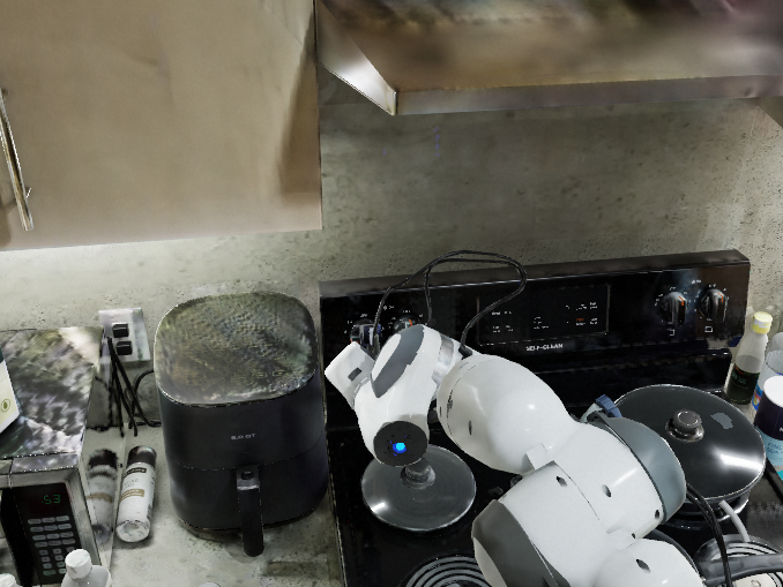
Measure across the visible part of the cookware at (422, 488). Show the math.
Physical size ≈ 19.0 cm
Edge pixels: (363, 503), (474, 477)
Apparent size = sqrt((474 - 363)^2 + (503 - 477)^2) = 114 px
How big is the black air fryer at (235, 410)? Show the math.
Physical size ≈ 42.5 cm
Edge pixels: (226, 293), (248, 555)
Apparent size = sqrt((248 - 226)^2 + (555 - 293)^2) = 263 px
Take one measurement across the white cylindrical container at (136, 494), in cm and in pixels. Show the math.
Physical size ≈ 13.5 cm
Edge pixels: (131, 541), (141, 462)
Apparent size = sqrt((141 - 131)^2 + (541 - 462)^2) = 80 px
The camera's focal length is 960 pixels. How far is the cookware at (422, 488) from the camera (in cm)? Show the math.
Distance from the camera = focal length * physical size / apparent size = 960 * 19.0 / 114 = 160.0 cm
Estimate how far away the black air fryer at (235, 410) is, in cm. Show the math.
Distance from the camera = focal length * physical size / apparent size = 960 * 42.5 / 263 = 155.1 cm
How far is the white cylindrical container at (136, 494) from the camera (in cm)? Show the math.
Distance from the camera = focal length * physical size / apparent size = 960 * 13.5 / 80 = 162.0 cm
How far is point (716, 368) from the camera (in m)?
1.777
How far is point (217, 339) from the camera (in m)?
1.525
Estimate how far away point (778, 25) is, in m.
1.134
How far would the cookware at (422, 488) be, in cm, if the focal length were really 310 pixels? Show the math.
Distance from the camera = focal length * physical size / apparent size = 310 * 19.0 / 114 = 51.7 cm
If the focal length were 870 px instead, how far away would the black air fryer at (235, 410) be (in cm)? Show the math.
Distance from the camera = focal length * physical size / apparent size = 870 * 42.5 / 263 = 140.6 cm
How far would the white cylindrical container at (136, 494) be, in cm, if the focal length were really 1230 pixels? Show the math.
Distance from the camera = focal length * physical size / apparent size = 1230 * 13.5 / 80 = 207.6 cm
